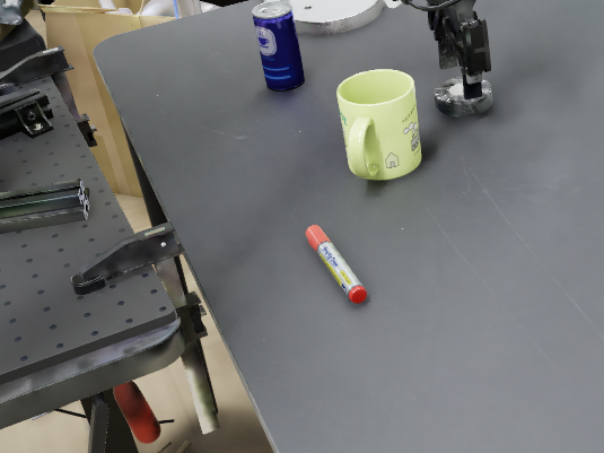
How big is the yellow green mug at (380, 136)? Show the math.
True size ≈ 12.6 cm
Edges: (373, 70), (386, 179)
Size in the image = √((386 − 373)² + (179 − 70)²) = 110 px
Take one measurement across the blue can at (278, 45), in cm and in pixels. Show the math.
True size ≈ 11.6 cm
Edges: (270, 1), (287, 90)
Size in the image = √((287 − 270)² + (90 − 1)²) = 91 px
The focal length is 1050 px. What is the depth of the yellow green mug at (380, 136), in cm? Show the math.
Depth = focal length × true size / size in the image = 1050 × 12.6 / 110 = 120.3 cm
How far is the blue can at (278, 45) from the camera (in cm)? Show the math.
Depth = focal length × true size / size in the image = 1050 × 11.6 / 91 = 133.8 cm
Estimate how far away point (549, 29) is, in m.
1.445
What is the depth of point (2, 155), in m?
1.181
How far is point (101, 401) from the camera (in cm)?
88.5
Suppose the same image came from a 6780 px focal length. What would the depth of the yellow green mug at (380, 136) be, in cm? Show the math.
Depth = focal length × true size / size in the image = 6780 × 12.6 / 110 = 776.6 cm
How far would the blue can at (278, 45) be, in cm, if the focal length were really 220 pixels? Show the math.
Depth = focal length × true size / size in the image = 220 × 11.6 / 91 = 28.0 cm
